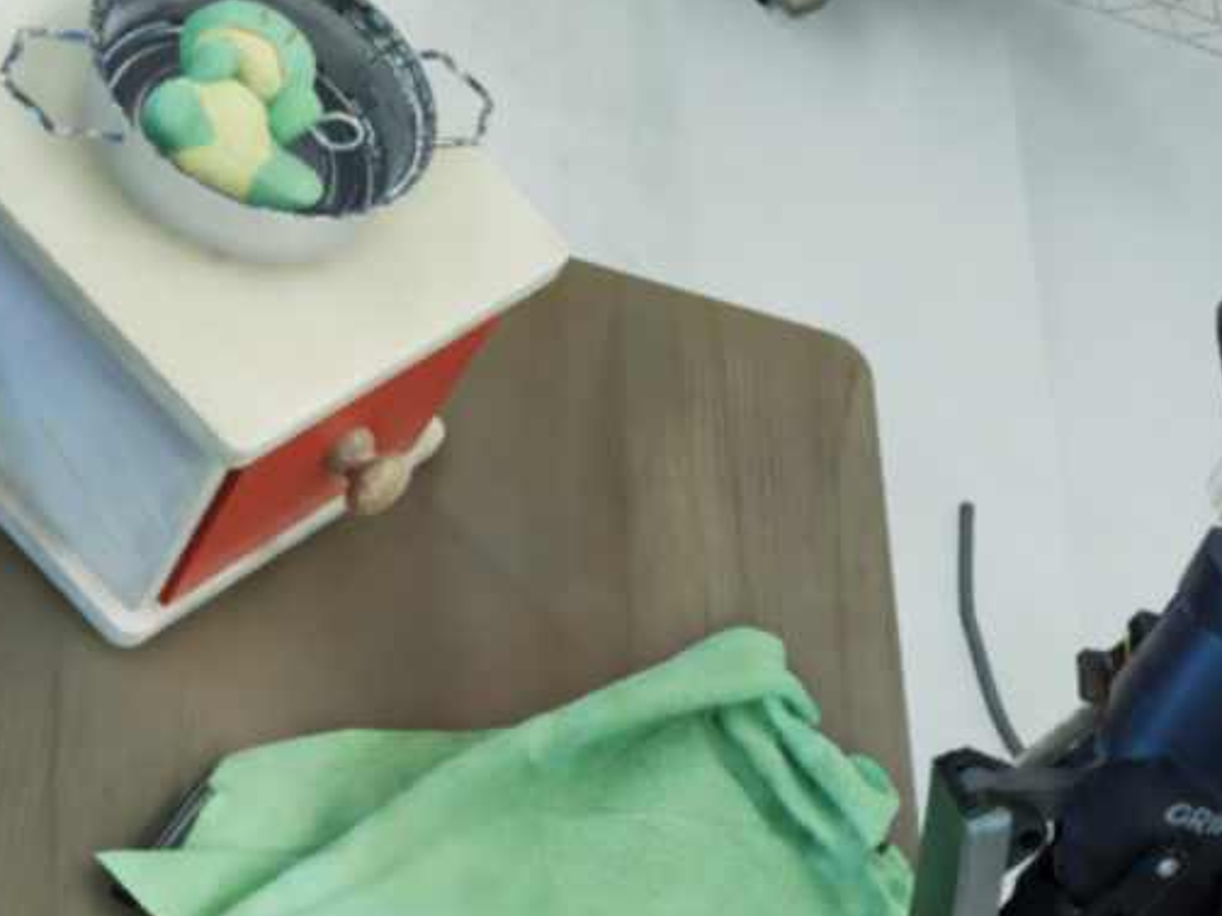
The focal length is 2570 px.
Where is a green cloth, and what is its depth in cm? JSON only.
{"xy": [725, 812], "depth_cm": 82.6}
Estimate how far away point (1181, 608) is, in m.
0.62
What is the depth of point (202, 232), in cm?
70.7
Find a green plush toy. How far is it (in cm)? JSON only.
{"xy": [258, 93], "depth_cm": 71.5}
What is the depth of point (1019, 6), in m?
2.42
